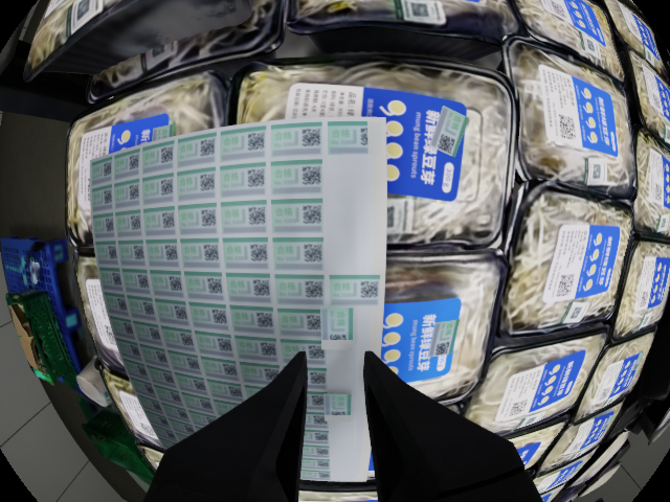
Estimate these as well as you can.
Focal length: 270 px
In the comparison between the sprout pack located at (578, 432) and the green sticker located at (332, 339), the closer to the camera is the green sticker.
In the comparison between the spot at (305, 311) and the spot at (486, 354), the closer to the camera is the spot at (305, 311).
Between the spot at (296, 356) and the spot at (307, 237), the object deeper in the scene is the spot at (307, 237).
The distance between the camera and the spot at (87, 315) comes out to 16.3 centimetres.
